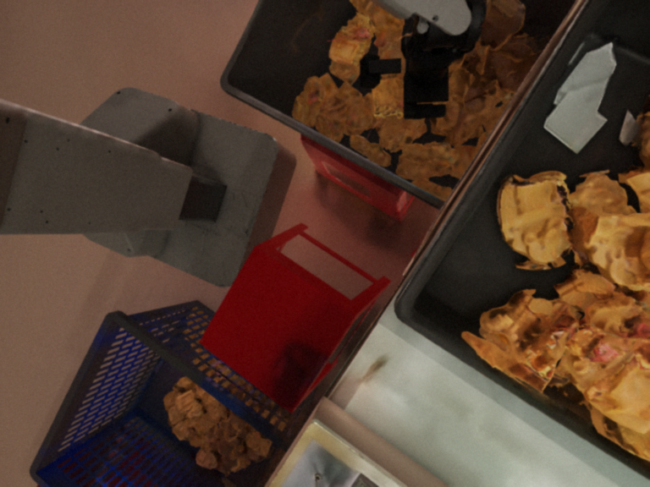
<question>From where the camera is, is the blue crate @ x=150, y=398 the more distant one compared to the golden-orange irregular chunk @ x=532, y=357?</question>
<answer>Yes</answer>
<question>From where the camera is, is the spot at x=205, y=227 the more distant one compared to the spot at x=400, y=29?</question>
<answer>Yes</answer>
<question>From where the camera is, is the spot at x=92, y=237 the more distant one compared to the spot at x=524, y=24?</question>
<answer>Yes</answer>
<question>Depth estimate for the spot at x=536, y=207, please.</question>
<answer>38.6 cm</answer>
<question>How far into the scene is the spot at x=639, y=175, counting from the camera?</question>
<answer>33.6 cm</answer>
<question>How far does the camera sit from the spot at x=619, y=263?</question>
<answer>33.8 cm</answer>
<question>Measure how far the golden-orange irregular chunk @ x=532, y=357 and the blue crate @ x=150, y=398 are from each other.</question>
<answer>151.9 cm</answer>
